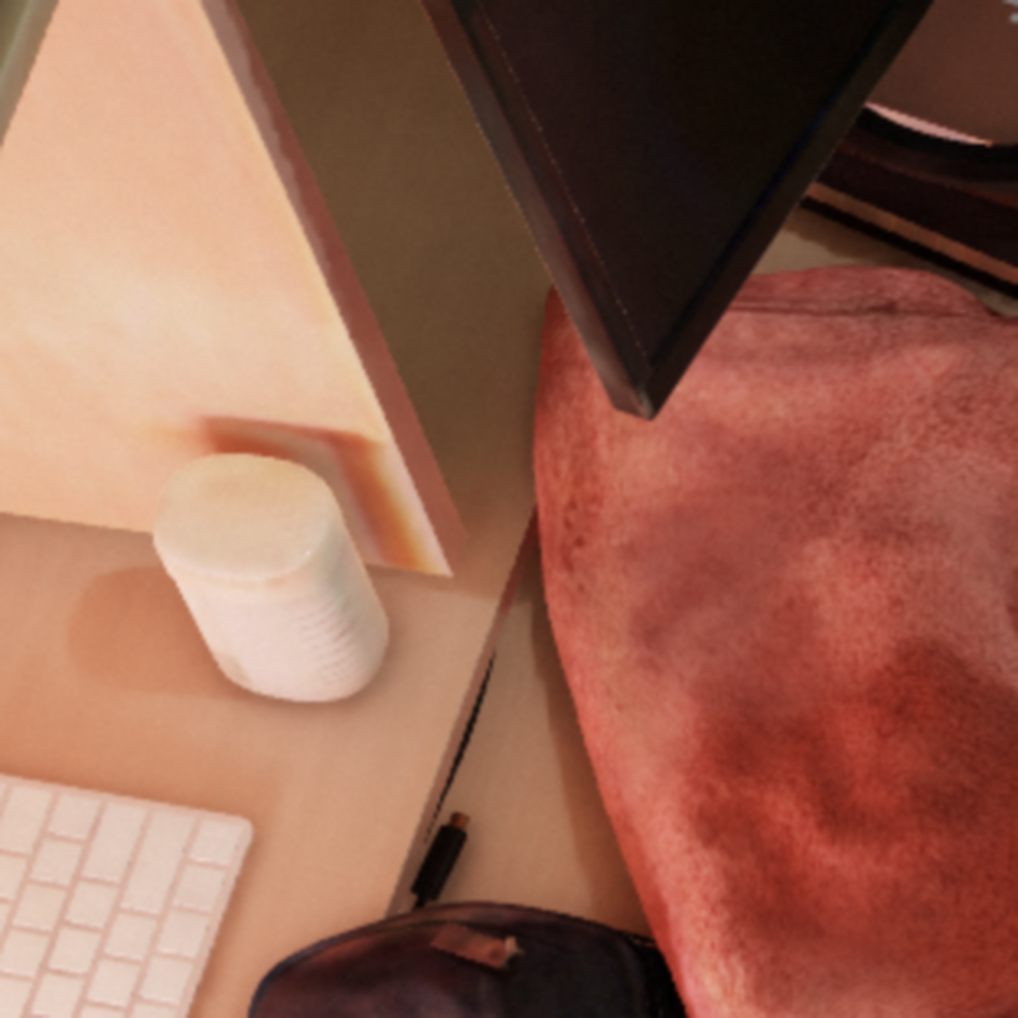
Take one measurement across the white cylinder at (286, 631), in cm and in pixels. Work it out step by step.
Physical size ≈ 6.3 cm
Edge pixels: (212, 653), (381, 604)
Size in pixels = √((381 - 212)² + (653 - 604)²) = 176 px
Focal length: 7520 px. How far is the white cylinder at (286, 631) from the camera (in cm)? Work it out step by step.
Distance = focal length × physical size / size in pixels = 7520 × 6.3 / 176 = 269.2 cm
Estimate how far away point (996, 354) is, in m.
2.669
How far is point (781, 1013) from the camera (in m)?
2.527
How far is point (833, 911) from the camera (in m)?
2.551
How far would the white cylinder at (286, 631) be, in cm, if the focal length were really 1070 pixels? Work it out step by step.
Distance = focal length × physical size / size in pixels = 1070 × 6.3 / 176 = 38.3 cm
